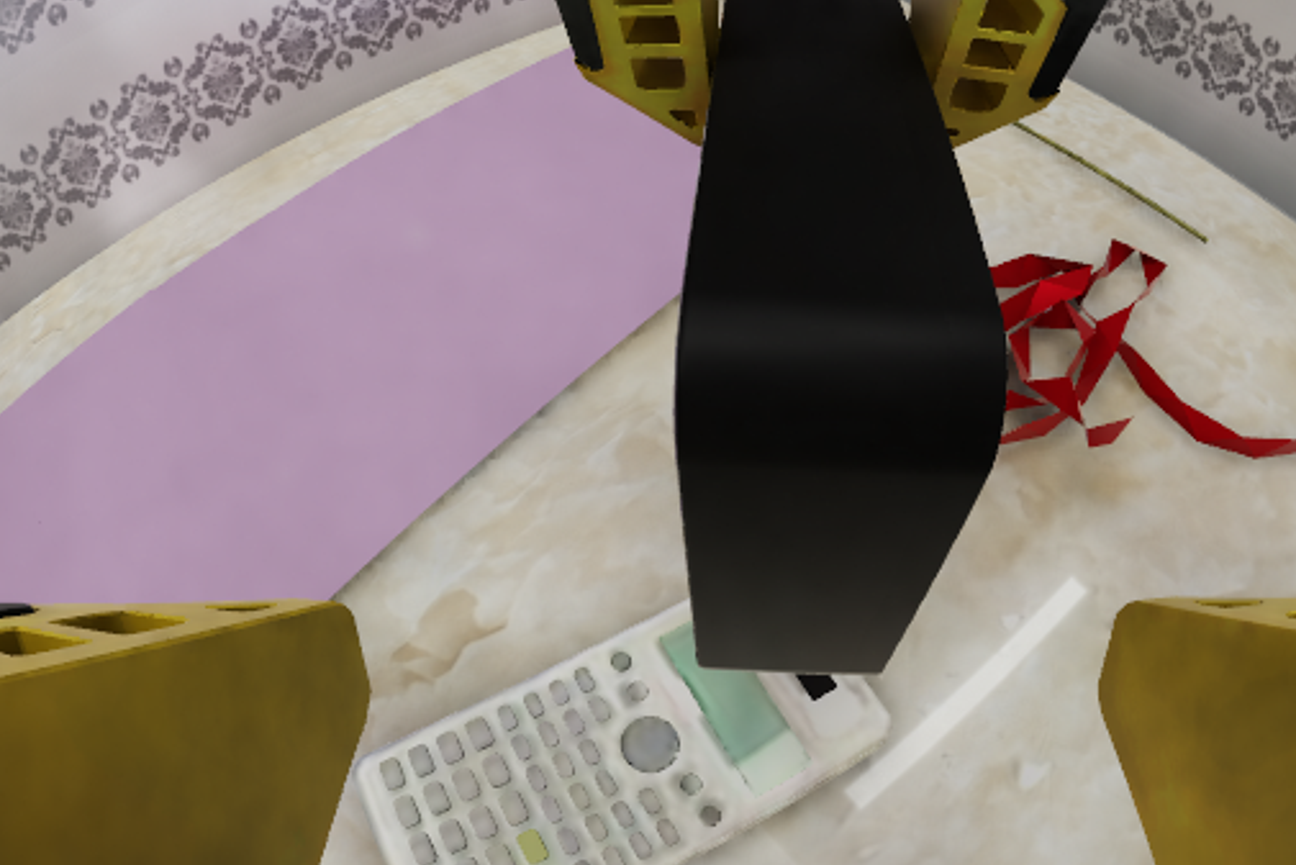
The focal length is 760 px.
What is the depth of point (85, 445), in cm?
29.8
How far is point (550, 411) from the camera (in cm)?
32.4
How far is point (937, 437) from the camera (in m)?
0.09
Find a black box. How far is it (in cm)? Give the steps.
Position in the image: (835, 352)
Opposite edges: (678, 323), (1005, 339)
Size in the image = √((1005 - 678)² + (339 - 323)²) = 327 px
Real size ≈ 4.0 cm
Depth = focal length · real size / size in the image = 760 · 4.0 / 327 = 9.3 cm
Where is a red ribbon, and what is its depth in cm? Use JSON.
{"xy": [1043, 291], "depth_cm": 35.3}
